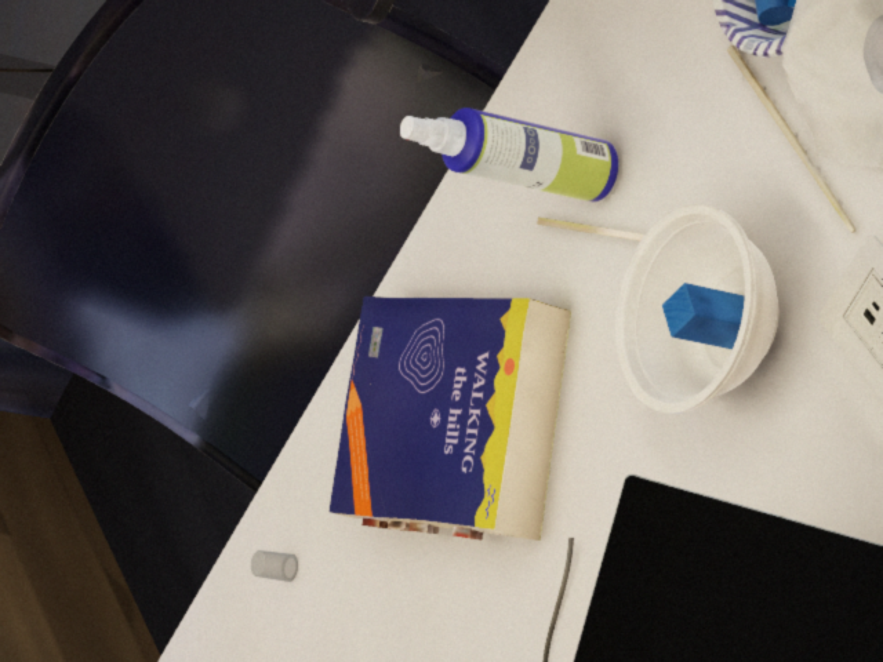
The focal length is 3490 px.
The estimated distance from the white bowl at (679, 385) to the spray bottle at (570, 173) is 0.7 ft.
